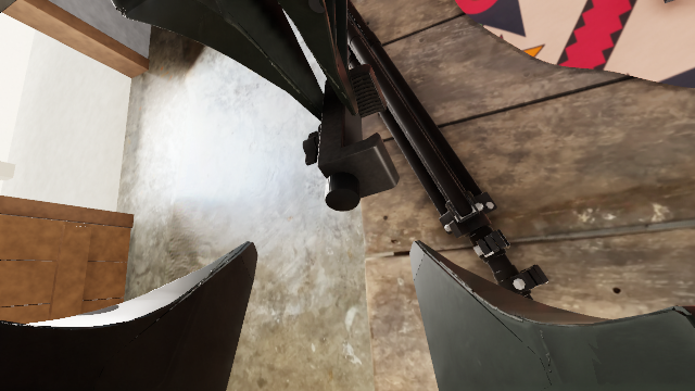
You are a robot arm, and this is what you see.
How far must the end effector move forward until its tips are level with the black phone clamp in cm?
2.0 centimetres
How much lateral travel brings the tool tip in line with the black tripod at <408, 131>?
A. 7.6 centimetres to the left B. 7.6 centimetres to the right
B.
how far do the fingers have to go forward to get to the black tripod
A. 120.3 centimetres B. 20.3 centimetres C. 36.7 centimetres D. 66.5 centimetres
B.
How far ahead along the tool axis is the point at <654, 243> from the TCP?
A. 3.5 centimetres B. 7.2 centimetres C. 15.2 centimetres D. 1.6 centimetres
B.
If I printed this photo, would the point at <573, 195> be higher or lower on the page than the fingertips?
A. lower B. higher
B.
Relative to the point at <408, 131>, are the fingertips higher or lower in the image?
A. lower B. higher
A.
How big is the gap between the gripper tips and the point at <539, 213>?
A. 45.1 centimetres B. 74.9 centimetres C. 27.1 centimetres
C.
